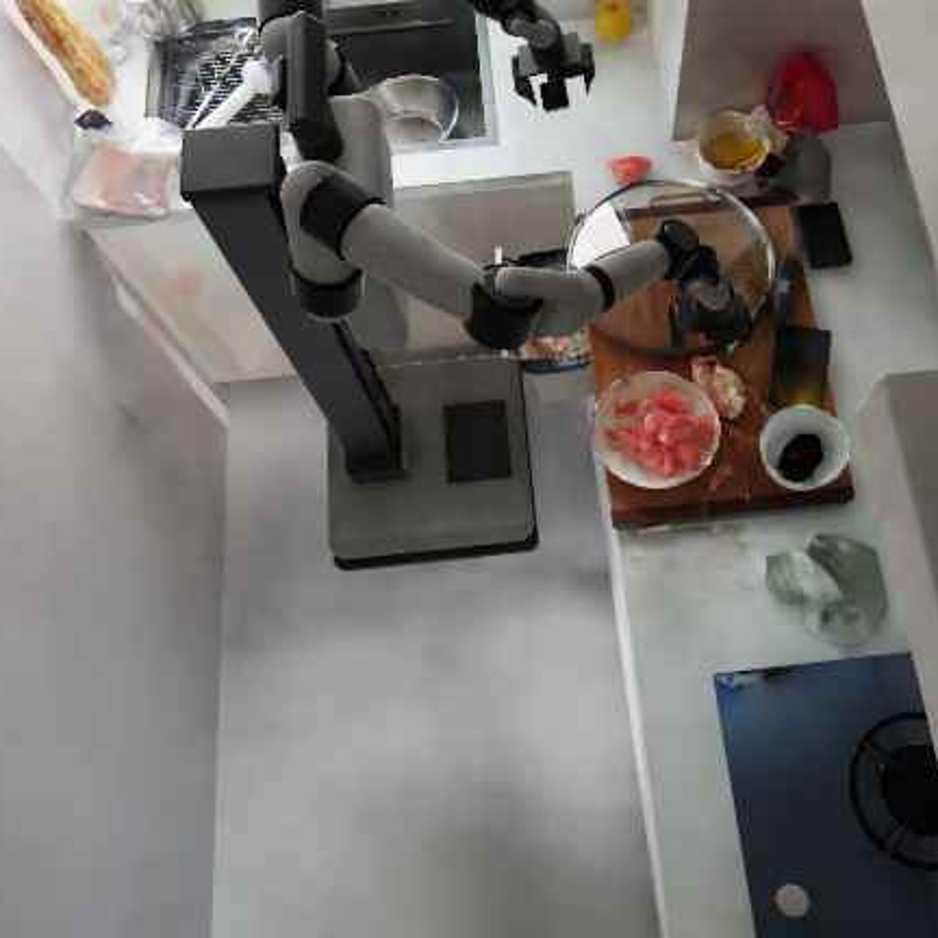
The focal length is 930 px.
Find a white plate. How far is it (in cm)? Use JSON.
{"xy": [702, 404], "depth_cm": 147.4}
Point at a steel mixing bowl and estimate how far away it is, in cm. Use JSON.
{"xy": [444, 105], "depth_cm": 196.4}
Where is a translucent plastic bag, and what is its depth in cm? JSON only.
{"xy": [150, 166], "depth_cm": 168.7}
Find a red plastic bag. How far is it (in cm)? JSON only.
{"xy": [800, 77], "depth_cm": 153.1}
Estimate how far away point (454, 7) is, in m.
1.90
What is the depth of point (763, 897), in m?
1.26
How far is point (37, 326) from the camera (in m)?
1.57
